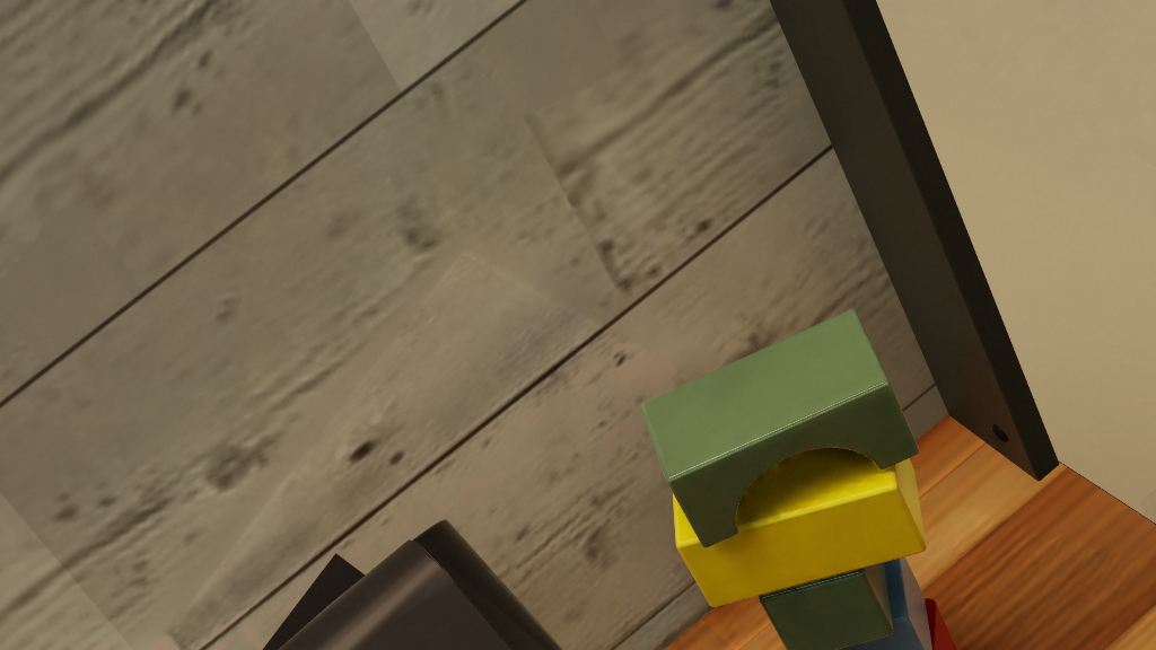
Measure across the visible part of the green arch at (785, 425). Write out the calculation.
True size: about 6.0 cm
Opposite edges: (666, 480), (888, 379)
Size in the image = sqrt((888 - 666)^2 + (480 - 379)^2) = 244 px
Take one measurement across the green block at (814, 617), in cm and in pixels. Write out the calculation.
True size: about 3.2 cm
Opposite edges: (774, 628), (888, 598)
Size in the image = sqrt((888 - 774)^2 + (628 - 598)^2) = 118 px
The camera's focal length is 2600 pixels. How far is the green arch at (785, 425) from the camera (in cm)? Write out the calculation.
Distance = focal length * true size / size in the image = 2600 * 6.0 / 244 = 63.9 cm
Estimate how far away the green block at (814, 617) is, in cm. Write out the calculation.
Distance = focal length * true size / size in the image = 2600 * 3.2 / 118 = 70.5 cm
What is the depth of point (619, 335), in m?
0.734
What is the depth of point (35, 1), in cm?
59.1
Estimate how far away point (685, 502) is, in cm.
65.3
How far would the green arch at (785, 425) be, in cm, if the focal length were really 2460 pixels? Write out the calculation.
Distance = focal length * true size / size in the image = 2460 * 6.0 / 244 = 60.5 cm
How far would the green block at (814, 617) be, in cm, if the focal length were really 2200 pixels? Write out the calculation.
Distance = focal length * true size / size in the image = 2200 * 3.2 / 118 = 59.7 cm
